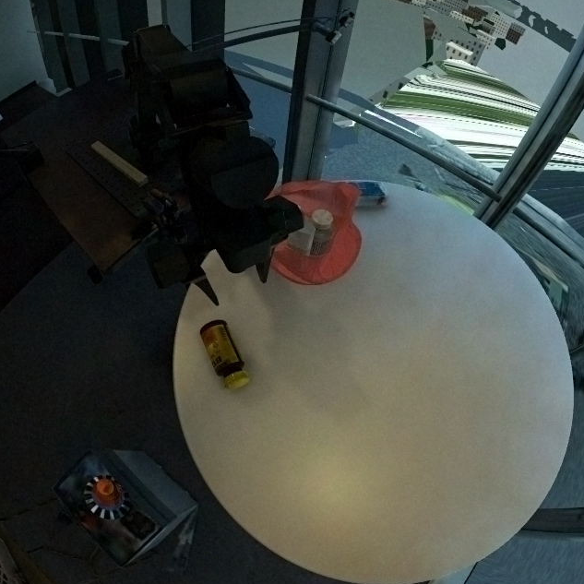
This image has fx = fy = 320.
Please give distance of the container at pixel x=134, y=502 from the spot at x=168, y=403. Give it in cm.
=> Approximately 63.5 cm.
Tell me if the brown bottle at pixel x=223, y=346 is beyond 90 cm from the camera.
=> No.
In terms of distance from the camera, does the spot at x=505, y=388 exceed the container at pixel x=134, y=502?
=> No.
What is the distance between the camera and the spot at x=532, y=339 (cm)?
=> Approximately 60.3 cm.
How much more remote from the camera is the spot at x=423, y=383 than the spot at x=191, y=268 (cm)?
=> Approximately 20.3 cm.
